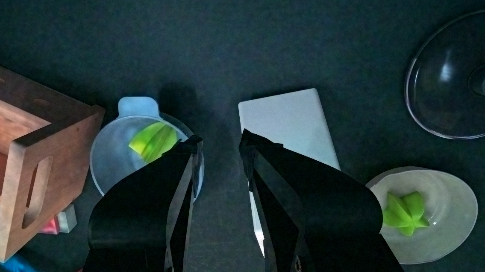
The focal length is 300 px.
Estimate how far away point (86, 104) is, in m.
0.343
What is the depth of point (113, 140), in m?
0.336
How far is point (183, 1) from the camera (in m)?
0.297
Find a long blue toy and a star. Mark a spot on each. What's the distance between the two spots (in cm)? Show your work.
Long blue toy: at (20, 271), depth ≈ 40.4 cm
Star: at (397, 213), depth ≈ 32.3 cm
Gap across the image ≈ 47.0 cm
Depth gap = 40.4 - 32.3 = 8.1 cm
Total distance = √(gap across the image² + depth gap²) = √(47.0² + 8.1²) = 47.7 cm
